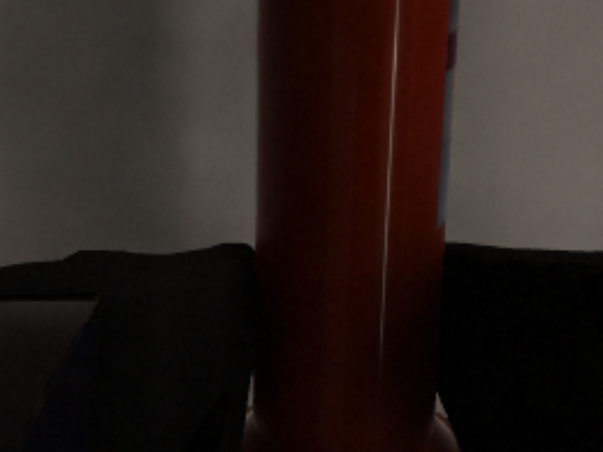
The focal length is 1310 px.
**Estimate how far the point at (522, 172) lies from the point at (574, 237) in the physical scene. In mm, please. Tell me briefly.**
Best guess: 10 mm.

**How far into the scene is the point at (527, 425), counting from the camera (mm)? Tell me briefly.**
Somewhere near 106 mm.

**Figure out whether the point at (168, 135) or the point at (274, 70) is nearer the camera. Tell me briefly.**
The point at (274, 70) is closer to the camera.

